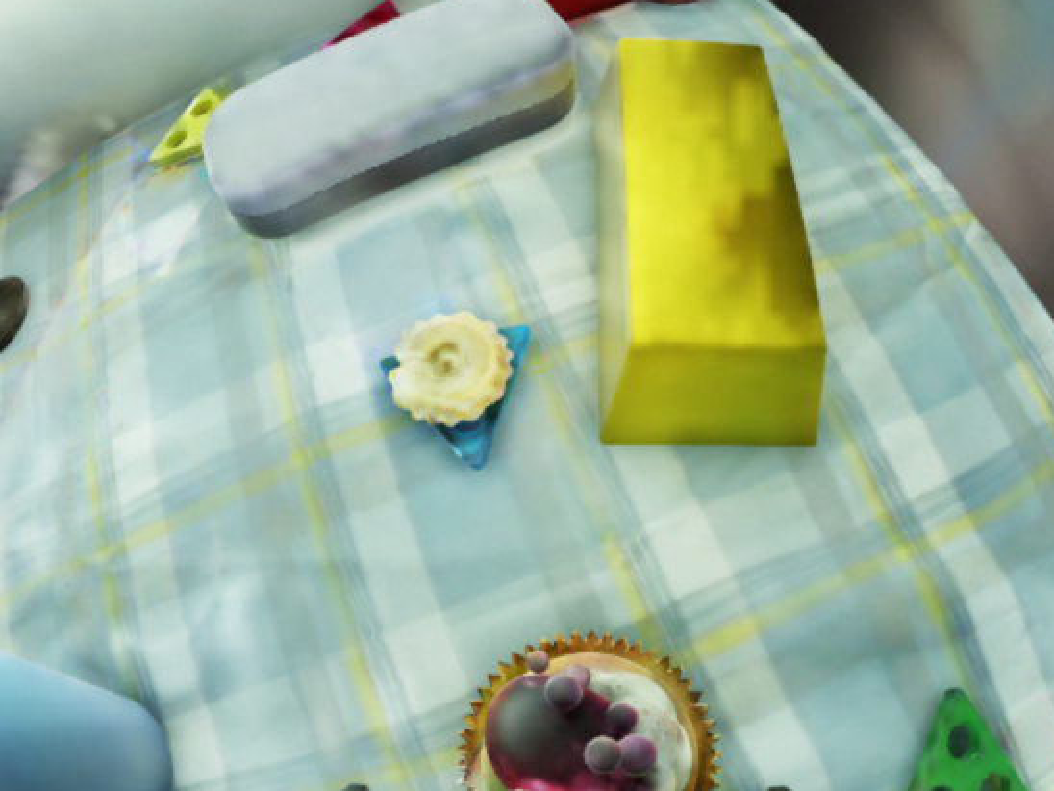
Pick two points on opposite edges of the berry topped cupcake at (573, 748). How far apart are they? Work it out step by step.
Real size: about 6.6 cm
Opposite edges: (457, 748), (711, 748)
Size in pixels = 711 - 457 = 254 px
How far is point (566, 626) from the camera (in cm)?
21.2
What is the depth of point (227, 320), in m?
0.246
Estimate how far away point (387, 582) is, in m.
0.216
